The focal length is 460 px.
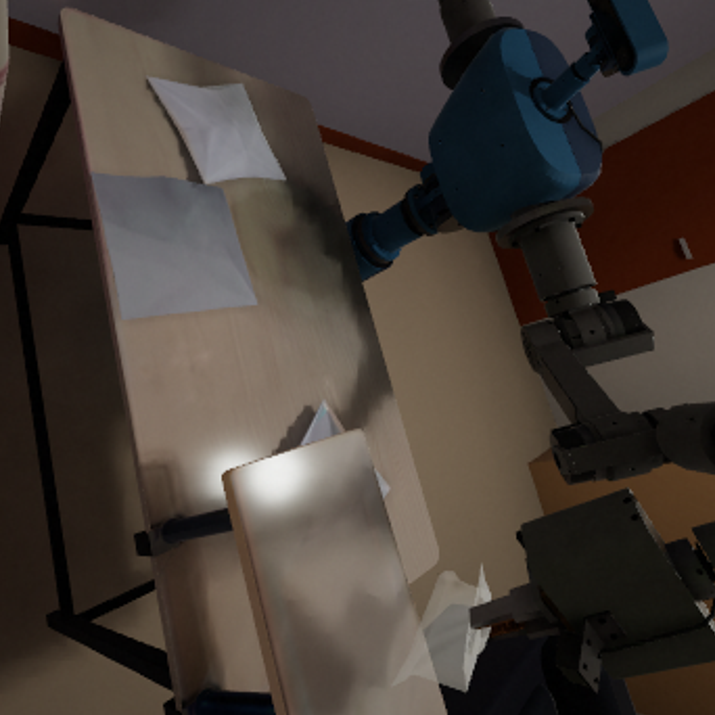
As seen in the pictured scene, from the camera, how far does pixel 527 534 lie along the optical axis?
36.1cm

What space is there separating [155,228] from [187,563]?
44.7cm

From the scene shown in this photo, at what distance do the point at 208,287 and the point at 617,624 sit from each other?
23.94 inches

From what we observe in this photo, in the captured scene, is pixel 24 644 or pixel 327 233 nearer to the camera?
pixel 327 233

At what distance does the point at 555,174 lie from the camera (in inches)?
28.01

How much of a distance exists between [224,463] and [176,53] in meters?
0.696

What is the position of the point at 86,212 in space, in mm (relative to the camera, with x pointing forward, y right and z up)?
(1316, -803, 437)

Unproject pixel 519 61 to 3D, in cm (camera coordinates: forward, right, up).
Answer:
(73.3, 26.8, 49.8)

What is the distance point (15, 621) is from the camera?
40.20 inches

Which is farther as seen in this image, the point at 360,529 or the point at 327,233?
the point at 327,233

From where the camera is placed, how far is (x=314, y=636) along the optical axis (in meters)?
0.426

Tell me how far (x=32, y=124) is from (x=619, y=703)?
240.6cm

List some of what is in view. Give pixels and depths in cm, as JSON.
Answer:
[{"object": "white cloth", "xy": [435, 642], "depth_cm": 45.1}, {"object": "large white folded paper", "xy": [222, 111], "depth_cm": 75.4}, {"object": "white creased paper sheet", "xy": [201, 260], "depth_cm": 68.9}]

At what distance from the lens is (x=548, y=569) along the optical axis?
0.335 m

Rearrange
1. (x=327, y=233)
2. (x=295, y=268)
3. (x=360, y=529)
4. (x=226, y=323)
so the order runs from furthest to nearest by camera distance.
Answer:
(x=327, y=233), (x=295, y=268), (x=226, y=323), (x=360, y=529)

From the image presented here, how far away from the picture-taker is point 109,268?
1.938 ft

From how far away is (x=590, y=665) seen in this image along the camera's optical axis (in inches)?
13.29

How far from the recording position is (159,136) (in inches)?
27.21
